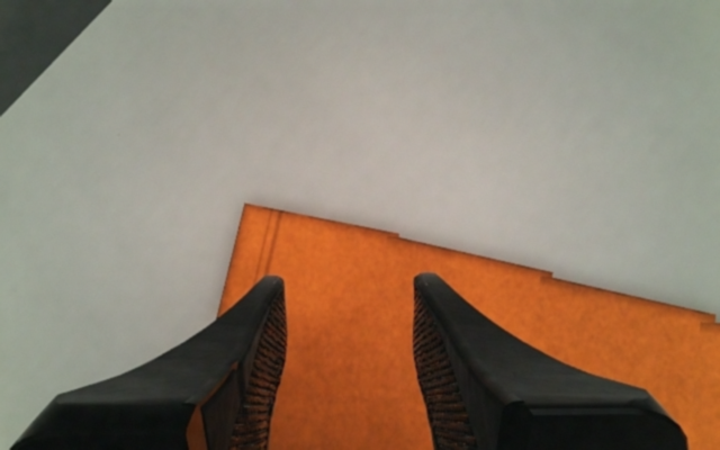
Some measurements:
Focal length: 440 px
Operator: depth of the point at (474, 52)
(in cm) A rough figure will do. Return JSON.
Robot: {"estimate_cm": 22}
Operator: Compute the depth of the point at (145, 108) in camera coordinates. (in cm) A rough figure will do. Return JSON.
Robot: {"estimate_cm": 23}
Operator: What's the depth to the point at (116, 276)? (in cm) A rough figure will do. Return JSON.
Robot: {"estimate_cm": 22}
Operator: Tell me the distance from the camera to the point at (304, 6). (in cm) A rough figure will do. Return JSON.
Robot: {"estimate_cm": 23}
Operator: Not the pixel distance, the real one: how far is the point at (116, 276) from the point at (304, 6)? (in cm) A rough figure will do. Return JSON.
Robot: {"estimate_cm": 17}
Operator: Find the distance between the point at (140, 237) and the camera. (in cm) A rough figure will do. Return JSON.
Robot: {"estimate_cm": 22}
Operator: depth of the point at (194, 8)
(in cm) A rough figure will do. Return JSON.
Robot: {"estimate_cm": 24}
